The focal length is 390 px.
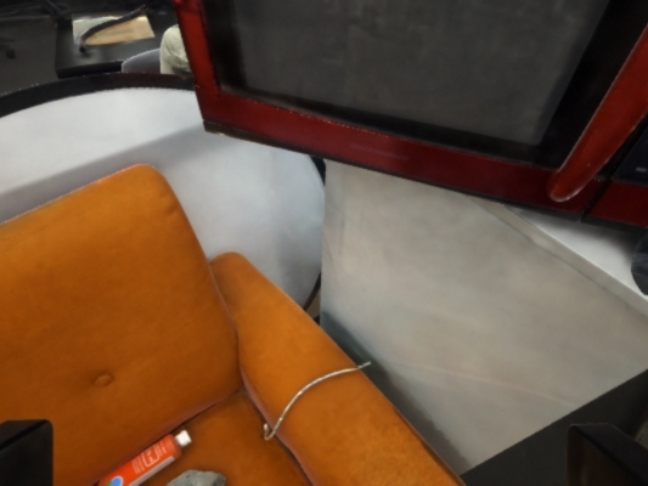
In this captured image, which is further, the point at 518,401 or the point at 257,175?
the point at 257,175

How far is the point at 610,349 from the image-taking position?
36.2 centimetres

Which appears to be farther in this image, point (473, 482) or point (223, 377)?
point (473, 482)

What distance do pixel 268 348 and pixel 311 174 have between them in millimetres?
468

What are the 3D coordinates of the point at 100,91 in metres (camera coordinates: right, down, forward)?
(-0.359, -0.244, 0.644)

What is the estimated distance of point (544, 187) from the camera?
0.32 m

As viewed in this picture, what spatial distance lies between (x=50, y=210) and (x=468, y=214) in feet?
2.09

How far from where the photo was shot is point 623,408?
128.3 centimetres

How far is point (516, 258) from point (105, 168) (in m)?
0.69

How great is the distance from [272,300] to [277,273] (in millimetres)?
319

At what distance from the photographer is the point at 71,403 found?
65.8cm

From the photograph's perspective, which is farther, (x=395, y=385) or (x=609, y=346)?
(x=395, y=385)

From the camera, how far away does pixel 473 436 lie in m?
0.67

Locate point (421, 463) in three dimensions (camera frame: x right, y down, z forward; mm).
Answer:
(168, 379, 657)

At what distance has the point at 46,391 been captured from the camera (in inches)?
24.86

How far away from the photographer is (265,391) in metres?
0.79

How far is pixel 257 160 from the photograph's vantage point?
0.91 m
